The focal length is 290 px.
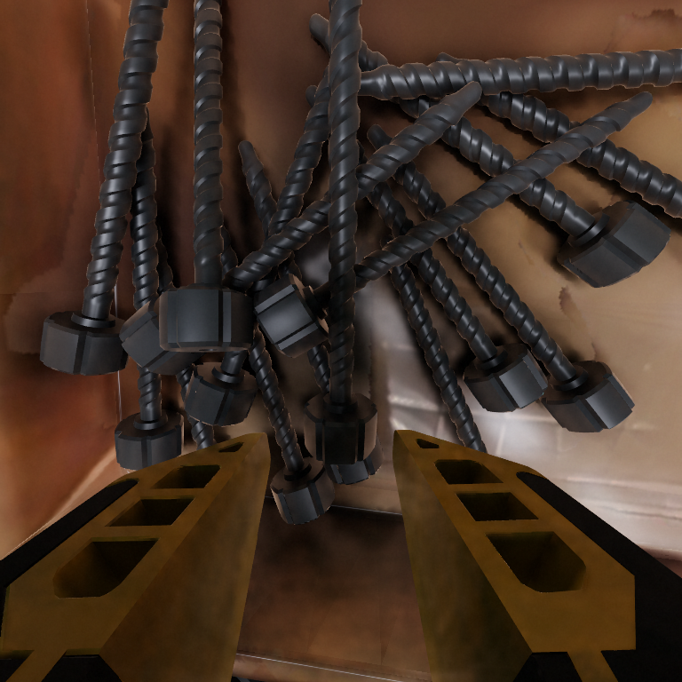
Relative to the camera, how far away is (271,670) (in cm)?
9.2

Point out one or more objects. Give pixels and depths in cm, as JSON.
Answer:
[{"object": "rod", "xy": [341, 432], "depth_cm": 9.2}]

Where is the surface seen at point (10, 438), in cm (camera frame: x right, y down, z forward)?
(-11.3, 3.3, 10.0)

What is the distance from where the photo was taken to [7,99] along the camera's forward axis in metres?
0.088

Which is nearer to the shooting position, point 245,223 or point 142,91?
point 142,91

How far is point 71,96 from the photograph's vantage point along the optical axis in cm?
10.5

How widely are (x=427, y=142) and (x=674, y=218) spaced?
0.339 ft

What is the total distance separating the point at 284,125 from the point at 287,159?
1.2 centimetres

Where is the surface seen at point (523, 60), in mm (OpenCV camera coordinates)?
(56, -85, 89)

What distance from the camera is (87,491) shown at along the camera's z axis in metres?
0.131

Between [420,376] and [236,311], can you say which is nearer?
[236,311]

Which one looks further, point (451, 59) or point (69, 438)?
point (69, 438)

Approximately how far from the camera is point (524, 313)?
0.108 m

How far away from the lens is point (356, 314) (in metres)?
0.126

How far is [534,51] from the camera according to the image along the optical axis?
10.2 cm

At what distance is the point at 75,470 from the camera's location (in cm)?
12.5

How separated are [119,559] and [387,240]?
11.3 centimetres

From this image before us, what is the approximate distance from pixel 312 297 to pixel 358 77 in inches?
2.33
